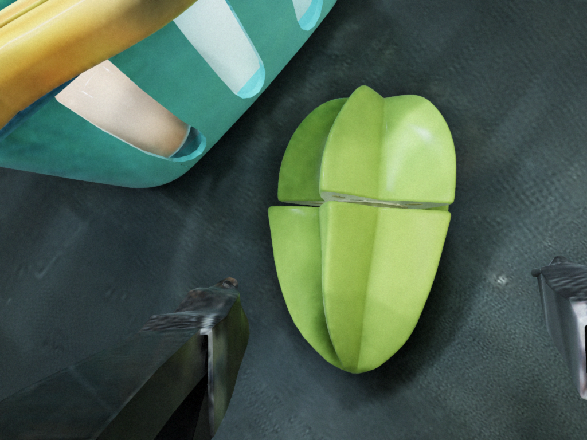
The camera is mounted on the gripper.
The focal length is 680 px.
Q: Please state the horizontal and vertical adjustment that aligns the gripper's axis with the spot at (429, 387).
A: 1.7 centimetres right, 4.6 centimetres down
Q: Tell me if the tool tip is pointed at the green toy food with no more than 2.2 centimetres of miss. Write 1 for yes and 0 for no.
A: 1
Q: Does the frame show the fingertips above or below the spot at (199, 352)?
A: above
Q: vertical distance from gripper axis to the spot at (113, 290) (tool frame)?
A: 4.3 centimetres down
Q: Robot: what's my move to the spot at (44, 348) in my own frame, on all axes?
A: 10.7 centimetres left, 6.2 centimetres down, 4.8 centimetres forward
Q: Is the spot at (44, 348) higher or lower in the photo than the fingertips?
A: lower
